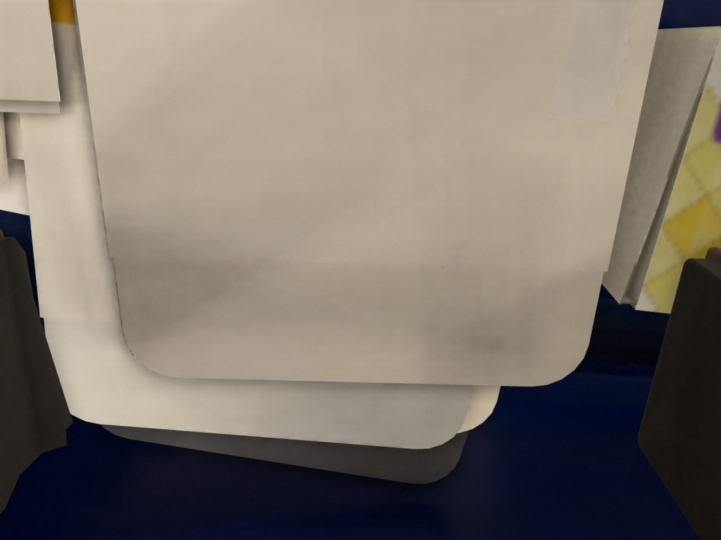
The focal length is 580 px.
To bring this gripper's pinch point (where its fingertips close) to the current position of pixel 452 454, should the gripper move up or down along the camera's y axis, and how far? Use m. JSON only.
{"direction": "down", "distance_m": 0.024}

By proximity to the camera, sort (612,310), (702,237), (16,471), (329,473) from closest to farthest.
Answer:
(16,471) < (702,237) < (329,473) < (612,310)

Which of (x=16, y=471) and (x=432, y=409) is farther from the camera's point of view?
(x=432, y=409)

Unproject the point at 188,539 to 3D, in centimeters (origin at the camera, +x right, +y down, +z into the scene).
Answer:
(-2.8, 4.3, 9.4)

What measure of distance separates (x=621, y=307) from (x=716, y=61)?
9.8 cm

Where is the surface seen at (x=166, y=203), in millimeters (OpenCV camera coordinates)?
(-24, -8, 73)

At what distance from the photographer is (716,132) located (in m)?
0.080

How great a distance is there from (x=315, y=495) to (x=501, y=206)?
0.207 ft

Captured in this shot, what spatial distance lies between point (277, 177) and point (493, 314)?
0.112 feet

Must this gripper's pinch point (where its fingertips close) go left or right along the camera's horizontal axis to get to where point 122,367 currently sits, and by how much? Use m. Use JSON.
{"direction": "left", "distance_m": 0.035}

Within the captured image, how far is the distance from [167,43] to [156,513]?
75 millimetres

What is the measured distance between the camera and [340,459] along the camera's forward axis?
0.338ft

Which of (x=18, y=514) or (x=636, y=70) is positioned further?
(x=18, y=514)

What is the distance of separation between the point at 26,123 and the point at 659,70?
0.091 meters

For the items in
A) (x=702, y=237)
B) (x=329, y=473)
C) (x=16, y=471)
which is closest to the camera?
(x=16, y=471)

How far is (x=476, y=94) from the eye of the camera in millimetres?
69

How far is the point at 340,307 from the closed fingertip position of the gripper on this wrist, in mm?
11

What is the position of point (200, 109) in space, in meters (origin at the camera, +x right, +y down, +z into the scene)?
(-0.019, -0.019, 0.069)

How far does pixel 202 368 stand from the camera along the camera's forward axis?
0.270 feet

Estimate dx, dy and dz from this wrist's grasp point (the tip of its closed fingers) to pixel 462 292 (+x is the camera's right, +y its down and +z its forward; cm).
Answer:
(1.4, -0.6, 1.0)

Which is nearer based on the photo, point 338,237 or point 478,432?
point 338,237

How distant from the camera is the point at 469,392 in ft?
0.298

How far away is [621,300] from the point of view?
0.295 ft

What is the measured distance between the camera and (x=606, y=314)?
16.4 centimetres

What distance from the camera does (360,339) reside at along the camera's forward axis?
0.081 metres

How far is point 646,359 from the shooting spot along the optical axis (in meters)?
0.159

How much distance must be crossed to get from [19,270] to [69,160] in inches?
0.78
